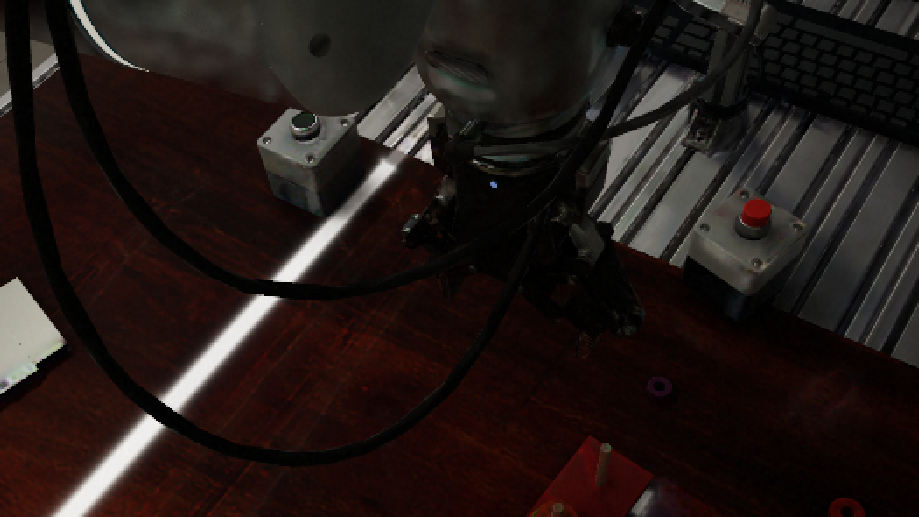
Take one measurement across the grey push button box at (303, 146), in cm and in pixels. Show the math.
Physical span ≈ 9.8 cm
Edges: (275, 122), (351, 189)
Span in the image = √((351 − 275)² + (189 − 122)²) = 101 px
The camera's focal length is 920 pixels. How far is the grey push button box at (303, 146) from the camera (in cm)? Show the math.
Depth = focal length × physical span ÷ span in the image = 920 × 9.8 ÷ 101 = 89.3 cm
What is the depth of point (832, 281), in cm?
81.0
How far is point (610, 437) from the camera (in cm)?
75.1
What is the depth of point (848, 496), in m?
0.704
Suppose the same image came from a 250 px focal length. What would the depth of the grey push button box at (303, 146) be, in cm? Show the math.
Depth = focal length × physical span ÷ span in the image = 250 × 9.8 ÷ 101 = 24.3 cm
